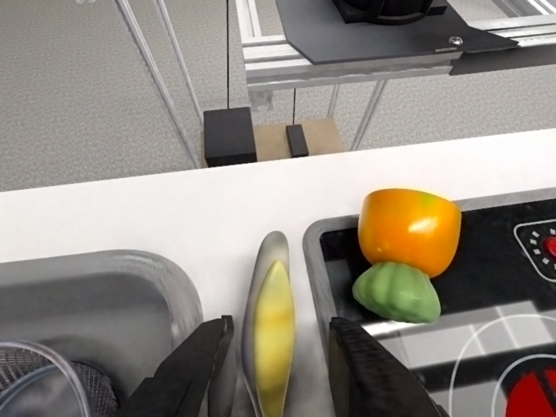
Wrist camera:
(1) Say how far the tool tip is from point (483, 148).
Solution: 6.5 inches
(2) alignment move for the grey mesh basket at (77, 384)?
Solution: Left by 3.5 inches / down by 0.9 inches
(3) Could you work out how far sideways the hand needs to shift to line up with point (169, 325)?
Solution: Left by 2.9 inches
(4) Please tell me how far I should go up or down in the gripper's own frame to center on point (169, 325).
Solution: Down by 1.0 inches
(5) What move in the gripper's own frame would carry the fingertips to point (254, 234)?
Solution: Left by 0.6 inches / up by 1.5 inches / forward by 1.4 inches
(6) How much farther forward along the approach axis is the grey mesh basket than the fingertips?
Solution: 0.5 inches
